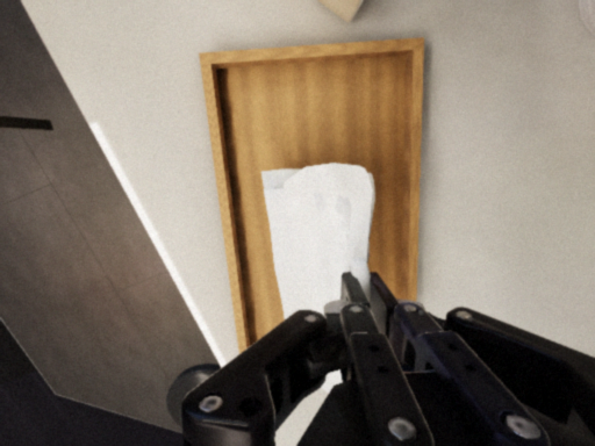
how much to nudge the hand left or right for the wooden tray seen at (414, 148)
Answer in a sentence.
Relative to the jaws, the side-to-side position of the wooden tray seen at (414, 148) is 6.7 cm to the right.
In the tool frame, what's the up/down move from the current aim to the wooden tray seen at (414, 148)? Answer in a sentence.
The up/down offset of the wooden tray seen at (414, 148) from the tool axis, in the gripper's own frame, is 7.1 cm up.
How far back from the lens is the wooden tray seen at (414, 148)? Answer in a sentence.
The wooden tray seen at (414, 148) is at a depth of 25.8 cm.
